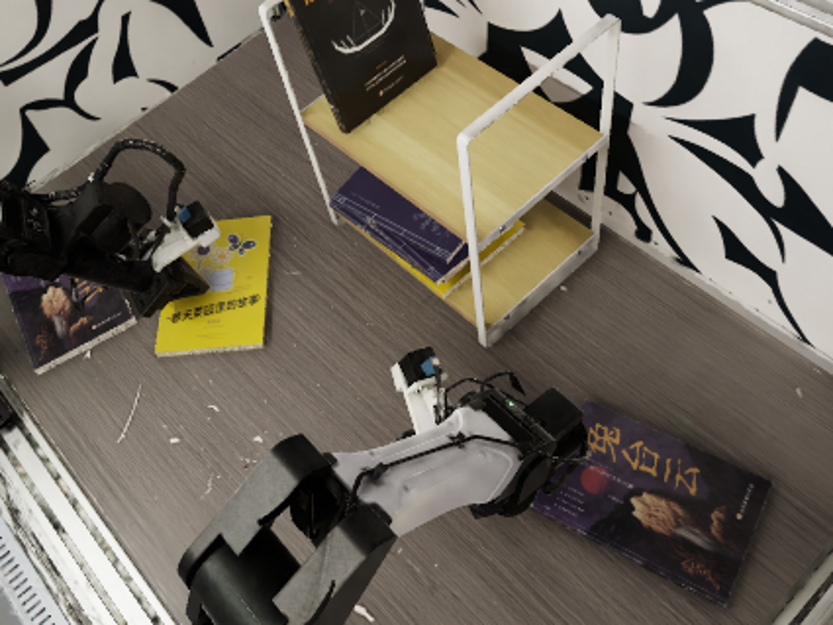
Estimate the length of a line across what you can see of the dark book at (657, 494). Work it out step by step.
Real size ≈ 14.6 cm
Endpoints: (625, 560), (684, 443)
Size in pixels = √((684 - 625)² + (560 - 443)²) = 131 px
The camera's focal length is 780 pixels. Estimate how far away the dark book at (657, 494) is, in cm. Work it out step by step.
Depth = focal length × real size / size in pixels = 780 × 14.6 / 131 = 86.9 cm
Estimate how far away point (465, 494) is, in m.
0.58
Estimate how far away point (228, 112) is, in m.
1.25
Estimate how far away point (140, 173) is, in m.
1.21
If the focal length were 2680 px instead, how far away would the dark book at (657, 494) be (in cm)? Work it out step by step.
Depth = focal length × real size / size in pixels = 2680 × 14.6 / 131 = 298.7 cm
